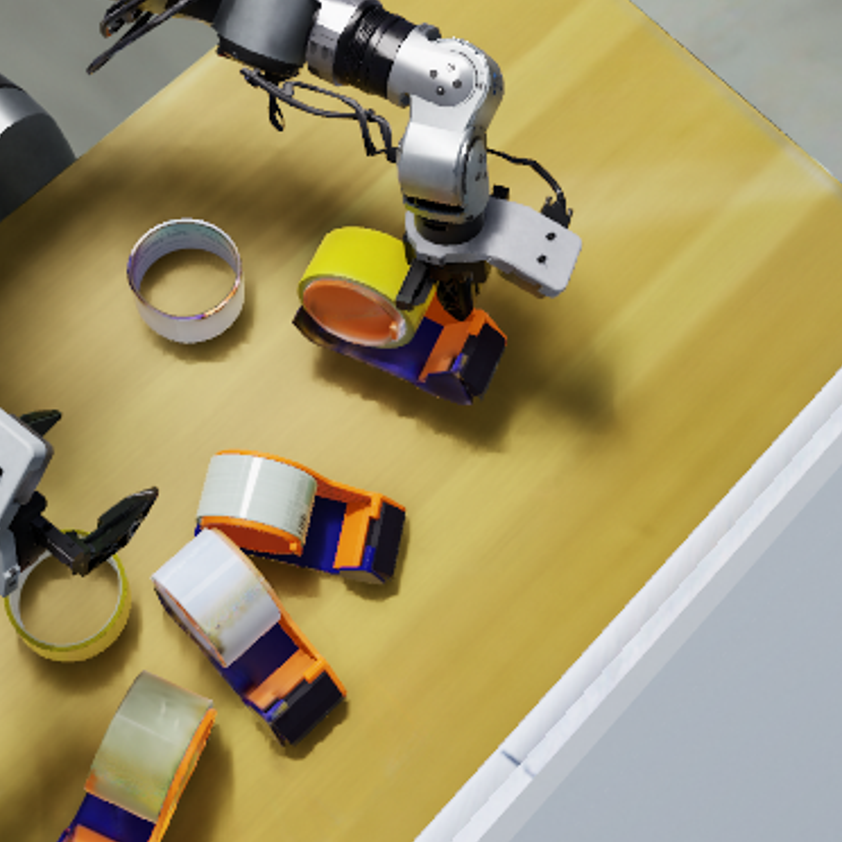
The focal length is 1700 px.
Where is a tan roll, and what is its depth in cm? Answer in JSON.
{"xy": [130, 761], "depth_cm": 111.3}
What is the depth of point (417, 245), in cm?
117.6
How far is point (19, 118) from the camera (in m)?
1.465
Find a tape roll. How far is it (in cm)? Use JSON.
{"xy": [272, 505], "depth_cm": 119.4}
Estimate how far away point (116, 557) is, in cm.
120.5
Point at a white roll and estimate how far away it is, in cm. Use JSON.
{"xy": [213, 318], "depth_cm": 128.8}
